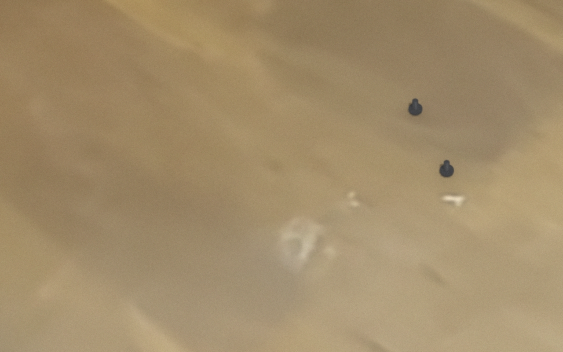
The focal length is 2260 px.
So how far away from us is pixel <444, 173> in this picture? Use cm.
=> About 72.0 centimeters.
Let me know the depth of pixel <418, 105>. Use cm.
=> About 73.8 centimeters.
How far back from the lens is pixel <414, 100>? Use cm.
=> About 73.4 centimeters.
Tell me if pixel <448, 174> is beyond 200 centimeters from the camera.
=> No.
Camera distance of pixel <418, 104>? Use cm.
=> About 73.5 centimeters.
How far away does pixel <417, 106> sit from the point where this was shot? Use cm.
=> About 73.6 centimeters.
